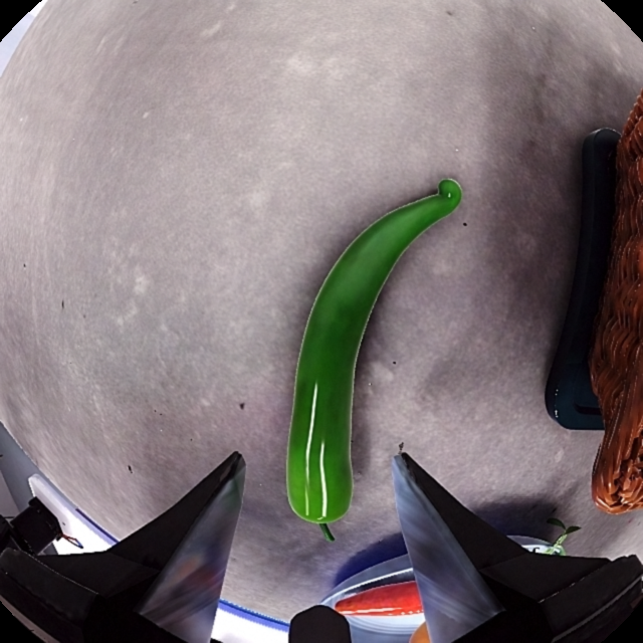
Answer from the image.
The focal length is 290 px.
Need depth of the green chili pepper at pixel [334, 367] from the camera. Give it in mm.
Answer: Approximately 96 millimeters.
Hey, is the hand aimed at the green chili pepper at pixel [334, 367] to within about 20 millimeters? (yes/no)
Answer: No.
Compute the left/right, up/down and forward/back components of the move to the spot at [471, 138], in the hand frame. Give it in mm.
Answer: 65 millimeters right, 123 millimeters up, 40 millimeters forward.
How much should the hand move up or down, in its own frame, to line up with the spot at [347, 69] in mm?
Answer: 156 millimeters up.
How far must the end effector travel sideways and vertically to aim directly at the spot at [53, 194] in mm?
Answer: 187 millimeters left, 123 millimeters up.
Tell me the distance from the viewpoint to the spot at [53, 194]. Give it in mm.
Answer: Approximately 130 millimeters.
